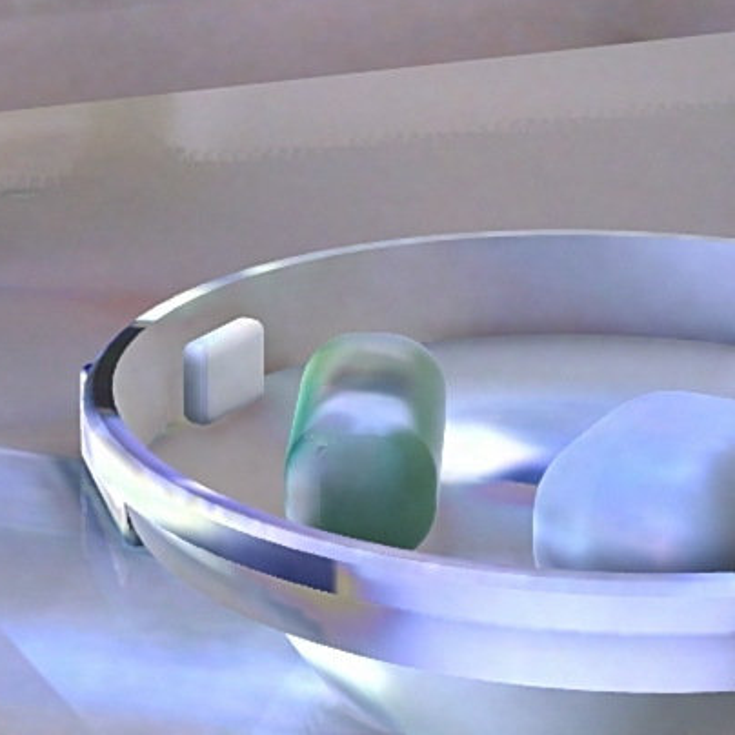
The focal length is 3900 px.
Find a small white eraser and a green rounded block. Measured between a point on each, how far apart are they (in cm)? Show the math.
Small white eraser: pixel (224, 381), depth ≈ 123.4 cm
Green rounded block: pixel (364, 419), depth ≈ 111.1 cm
Gap in the image plane ≈ 3.4 cm
Depth gap = 123.4 − 111.1 = 12.3 cm
Straight-line distance = √(gap in the image plane² + depth gap²) = √(3.4² + 12.3²) = 12.8 cm
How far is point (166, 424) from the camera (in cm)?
123.5
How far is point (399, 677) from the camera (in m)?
1.127
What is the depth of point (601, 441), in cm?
106.3
